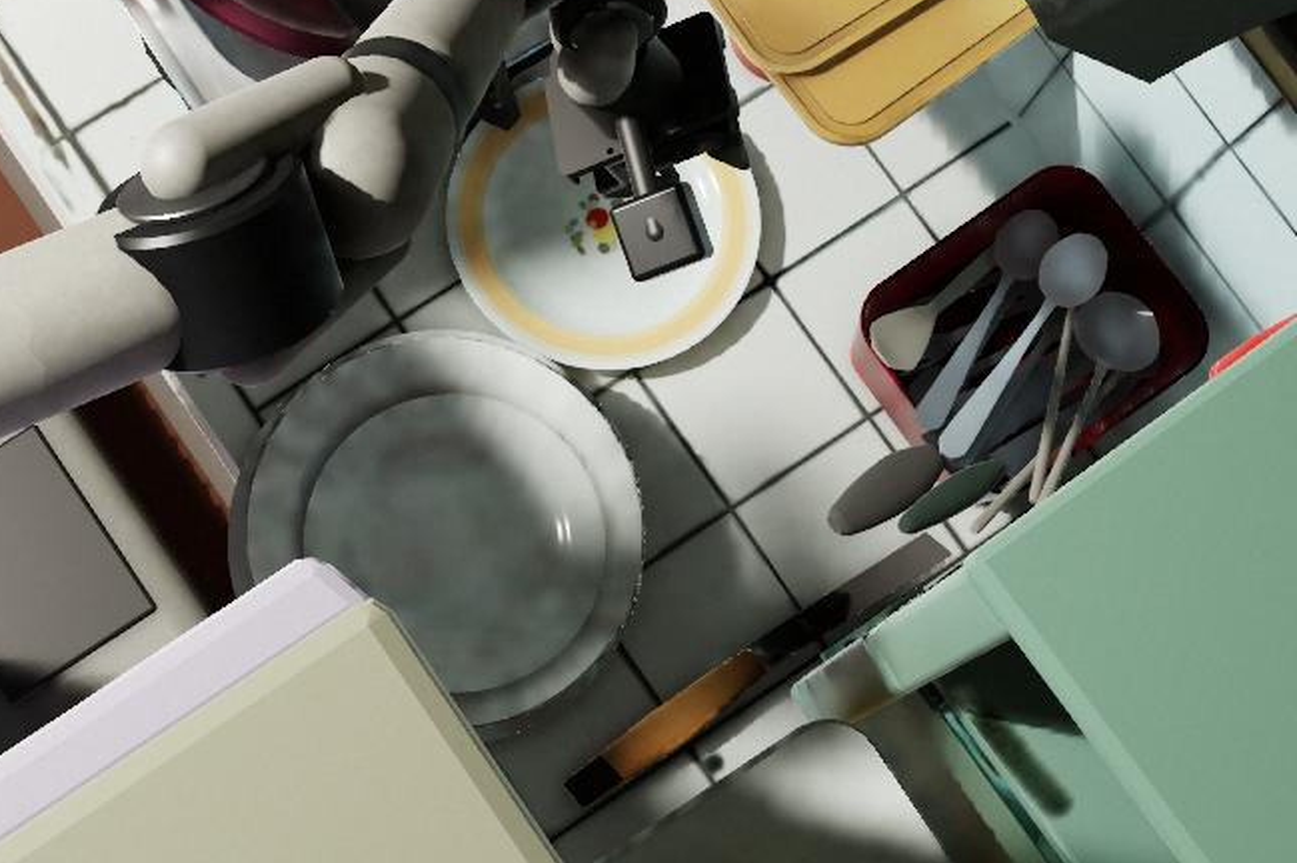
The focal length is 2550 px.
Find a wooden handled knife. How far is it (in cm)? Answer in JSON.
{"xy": [634, 748], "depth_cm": 155.4}
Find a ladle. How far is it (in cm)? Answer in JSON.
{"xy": [1126, 336], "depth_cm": 163.8}
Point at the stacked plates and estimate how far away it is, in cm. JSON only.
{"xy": [438, 358], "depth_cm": 155.4}
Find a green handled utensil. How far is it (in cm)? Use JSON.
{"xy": [1002, 464], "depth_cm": 155.3}
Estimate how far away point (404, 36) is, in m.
1.11
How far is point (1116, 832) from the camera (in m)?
1.32
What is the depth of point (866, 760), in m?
1.34
